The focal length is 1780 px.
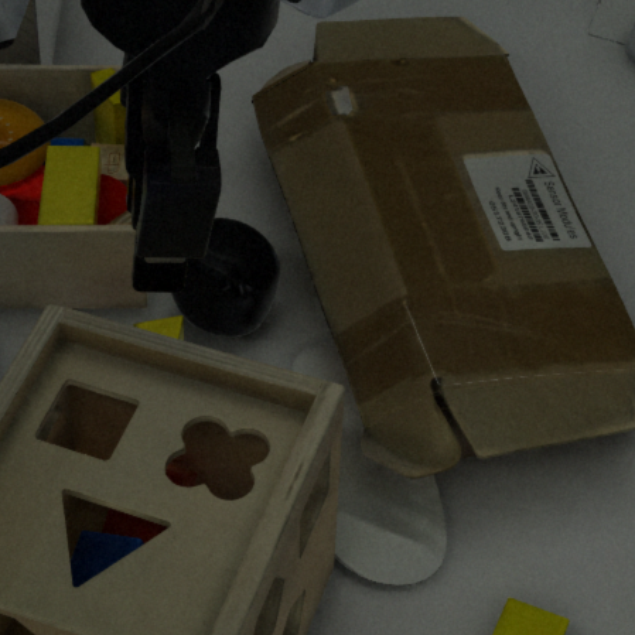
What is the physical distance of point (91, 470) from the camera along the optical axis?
29.31 inches

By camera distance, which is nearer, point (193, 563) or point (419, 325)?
point (193, 563)

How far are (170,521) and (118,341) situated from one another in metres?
0.092

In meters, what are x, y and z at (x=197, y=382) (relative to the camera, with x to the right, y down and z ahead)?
(-0.053, 0.028, 0.777)

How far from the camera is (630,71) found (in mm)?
1116

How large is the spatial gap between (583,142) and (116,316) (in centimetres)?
30.7

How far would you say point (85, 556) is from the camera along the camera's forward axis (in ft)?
2.550

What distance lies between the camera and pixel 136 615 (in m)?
0.699

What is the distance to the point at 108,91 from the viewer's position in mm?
563

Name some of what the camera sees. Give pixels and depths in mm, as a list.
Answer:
- wooden shape sorter box [81, 388]: 813 mm
- brown cardboard package [475, 361]: 877 mm

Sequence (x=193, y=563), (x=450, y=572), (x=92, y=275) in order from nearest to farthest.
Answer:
(x=193, y=563)
(x=450, y=572)
(x=92, y=275)

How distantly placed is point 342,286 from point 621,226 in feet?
0.643

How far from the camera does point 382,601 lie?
858 mm

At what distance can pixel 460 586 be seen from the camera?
34.04 inches

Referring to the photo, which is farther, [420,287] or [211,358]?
[420,287]

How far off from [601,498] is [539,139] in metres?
0.219

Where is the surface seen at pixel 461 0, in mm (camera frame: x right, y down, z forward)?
(94, -206, 1156)

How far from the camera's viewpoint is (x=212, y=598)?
2.313ft
